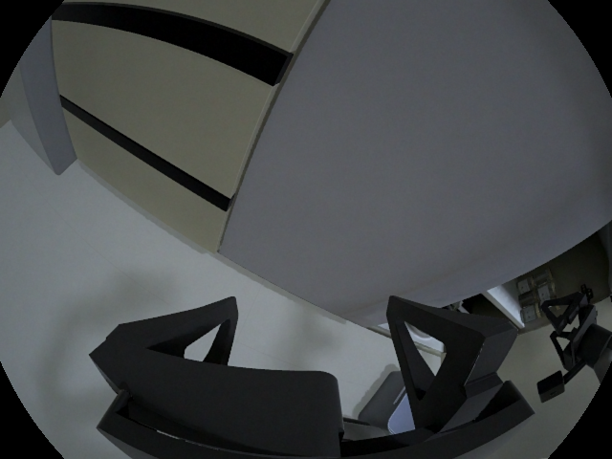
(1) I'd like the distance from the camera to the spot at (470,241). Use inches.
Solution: Its depth is about 10.8 inches.
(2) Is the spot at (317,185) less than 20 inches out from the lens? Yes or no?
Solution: yes
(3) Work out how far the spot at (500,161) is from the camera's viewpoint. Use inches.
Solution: I'd say 7.0 inches.
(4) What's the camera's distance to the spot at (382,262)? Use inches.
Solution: Depth: 14.7 inches.
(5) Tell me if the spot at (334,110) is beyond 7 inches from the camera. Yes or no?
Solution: yes
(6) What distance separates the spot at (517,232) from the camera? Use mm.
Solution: The depth is 228 millimetres.
